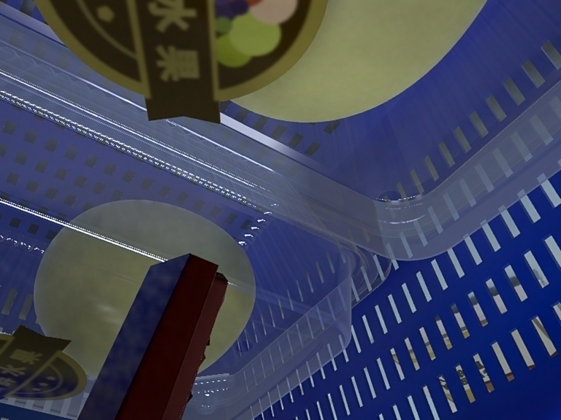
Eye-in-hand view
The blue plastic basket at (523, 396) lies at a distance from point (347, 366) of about 7.1 cm.
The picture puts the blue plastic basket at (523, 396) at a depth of 16.1 cm.
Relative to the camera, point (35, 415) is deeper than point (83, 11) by 13.7 cm.
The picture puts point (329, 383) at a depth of 22.6 cm.
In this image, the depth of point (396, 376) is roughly 19.9 cm.
